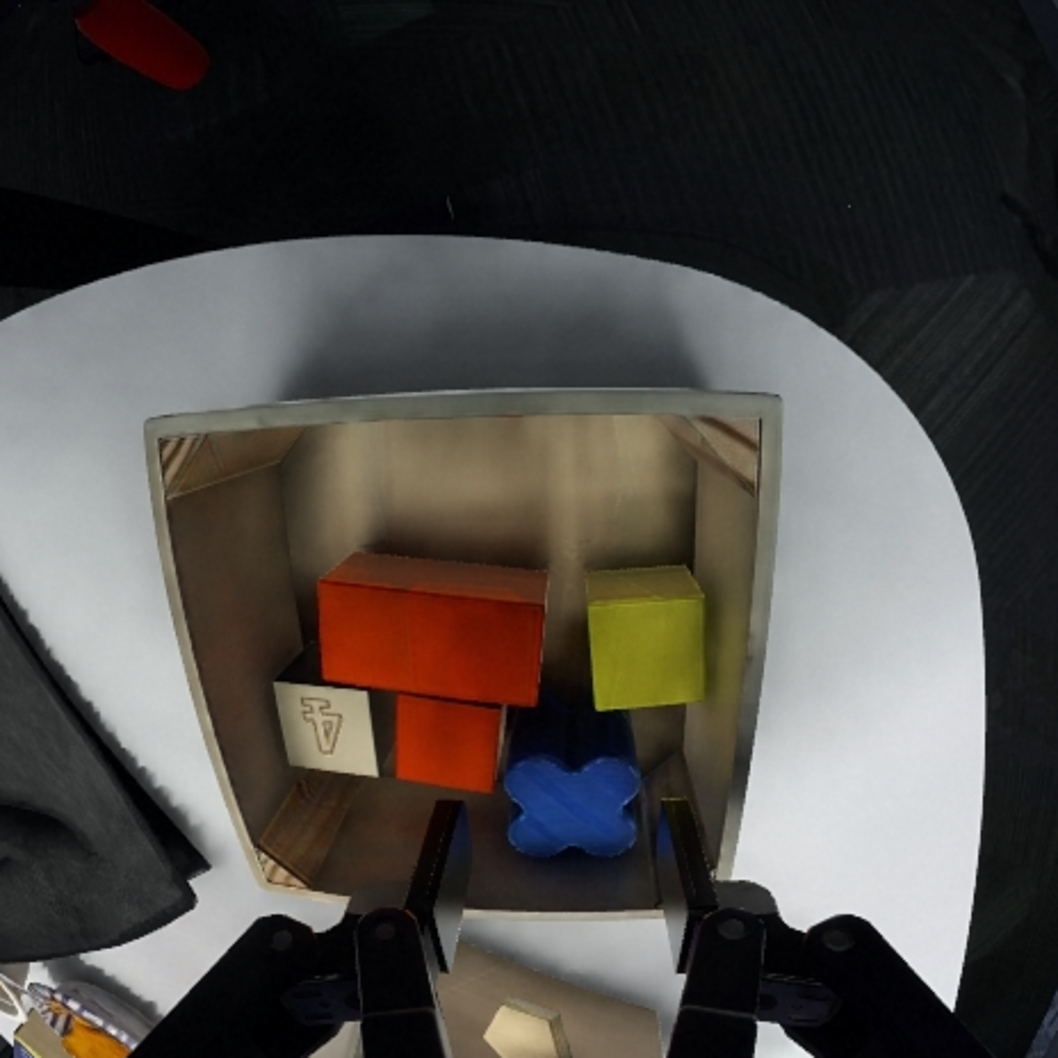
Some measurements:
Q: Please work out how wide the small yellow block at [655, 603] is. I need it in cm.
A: 2.9 centimeters
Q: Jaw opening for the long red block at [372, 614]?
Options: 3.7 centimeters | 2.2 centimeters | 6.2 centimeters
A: 3.7 centimeters
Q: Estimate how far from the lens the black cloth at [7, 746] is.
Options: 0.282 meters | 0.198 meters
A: 0.198 meters
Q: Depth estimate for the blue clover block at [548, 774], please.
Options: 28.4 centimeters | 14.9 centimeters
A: 14.9 centimeters
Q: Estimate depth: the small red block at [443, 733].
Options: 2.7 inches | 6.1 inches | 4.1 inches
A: 6.1 inches
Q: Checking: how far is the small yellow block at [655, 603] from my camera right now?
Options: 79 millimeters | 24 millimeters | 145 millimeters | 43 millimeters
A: 145 millimeters
